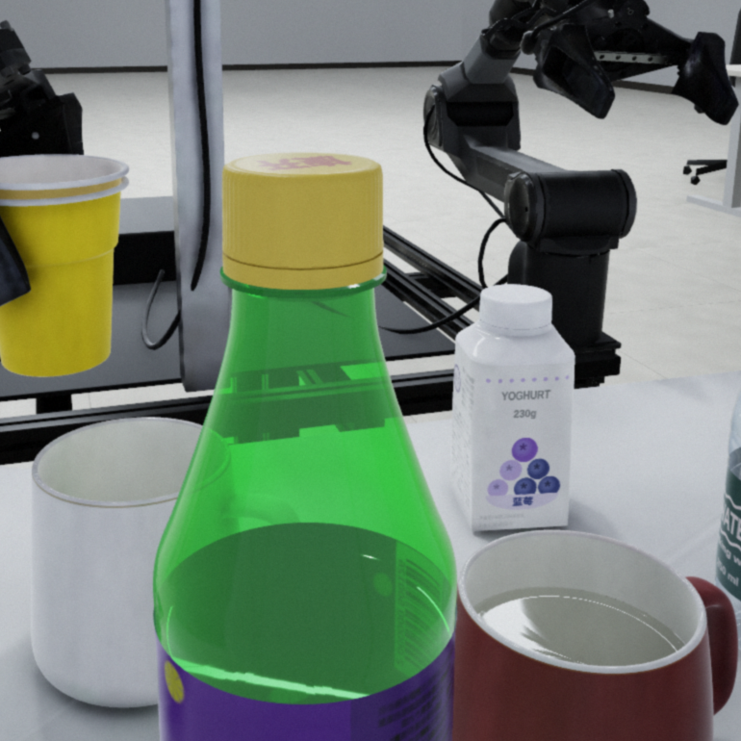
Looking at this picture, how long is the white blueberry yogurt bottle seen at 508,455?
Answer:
That's around 10.7 centimetres.
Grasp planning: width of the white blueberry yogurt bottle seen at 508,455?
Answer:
It's about 7.0 centimetres across.
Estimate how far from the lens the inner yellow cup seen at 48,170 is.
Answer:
Depth: 45.4 centimetres.
